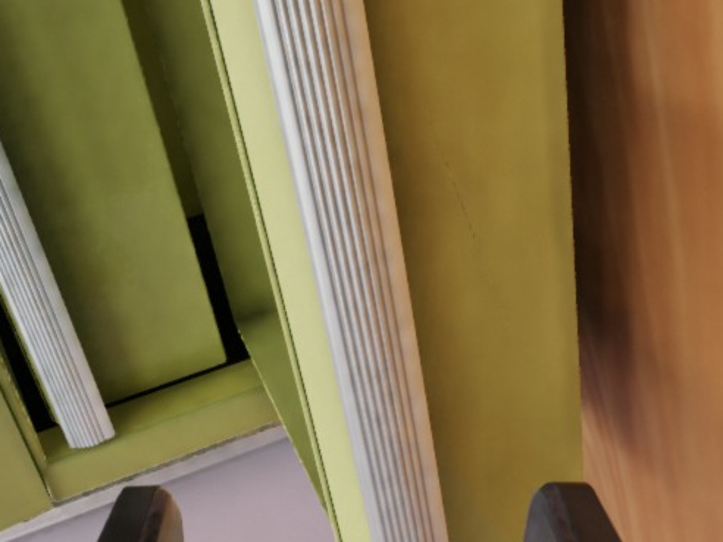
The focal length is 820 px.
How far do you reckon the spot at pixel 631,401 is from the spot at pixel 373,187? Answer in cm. 11.3
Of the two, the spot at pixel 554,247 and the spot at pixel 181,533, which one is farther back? spot at pixel 554,247
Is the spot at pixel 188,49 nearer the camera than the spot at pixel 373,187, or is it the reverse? spot at pixel 373,187
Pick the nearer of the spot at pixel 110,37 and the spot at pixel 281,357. spot at pixel 110,37
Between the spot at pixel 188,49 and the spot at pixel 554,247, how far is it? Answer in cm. 13.4
